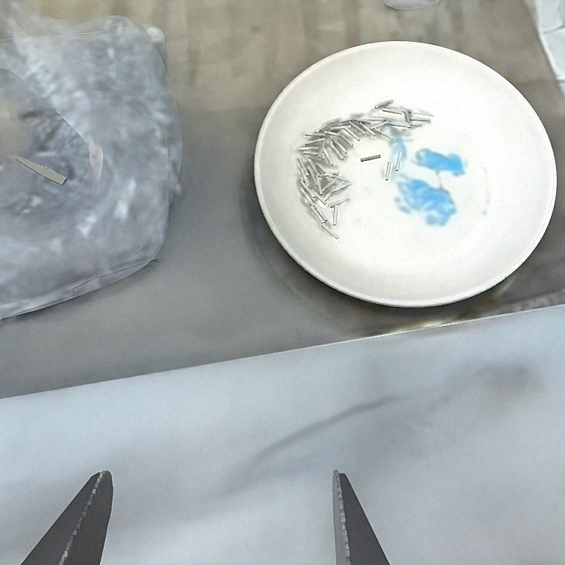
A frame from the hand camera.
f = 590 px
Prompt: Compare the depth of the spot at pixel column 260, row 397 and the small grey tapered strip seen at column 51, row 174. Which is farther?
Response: small grey tapered strip seen at column 51, row 174

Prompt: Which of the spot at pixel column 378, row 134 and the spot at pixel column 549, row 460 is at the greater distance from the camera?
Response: spot at pixel column 378, row 134

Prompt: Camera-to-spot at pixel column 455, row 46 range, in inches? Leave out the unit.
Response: 11.2

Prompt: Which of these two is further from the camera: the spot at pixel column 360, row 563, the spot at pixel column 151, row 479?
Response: spot at pixel column 151, row 479

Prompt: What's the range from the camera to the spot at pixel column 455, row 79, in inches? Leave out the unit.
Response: 10.3

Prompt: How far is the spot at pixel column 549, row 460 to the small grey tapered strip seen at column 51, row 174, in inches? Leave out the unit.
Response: 9.1

